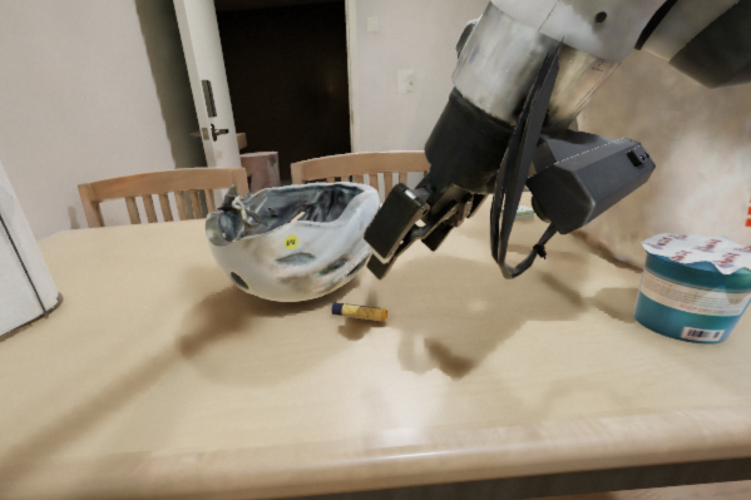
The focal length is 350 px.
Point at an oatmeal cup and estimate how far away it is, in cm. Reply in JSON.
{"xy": [687, 287], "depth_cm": 32.6}
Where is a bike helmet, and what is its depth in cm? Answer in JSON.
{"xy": [332, 242], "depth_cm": 39.5}
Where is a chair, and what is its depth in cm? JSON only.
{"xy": [92, 197], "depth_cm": 100.3}
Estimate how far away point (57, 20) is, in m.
1.02
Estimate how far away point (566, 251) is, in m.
0.56
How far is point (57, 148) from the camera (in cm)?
97.7
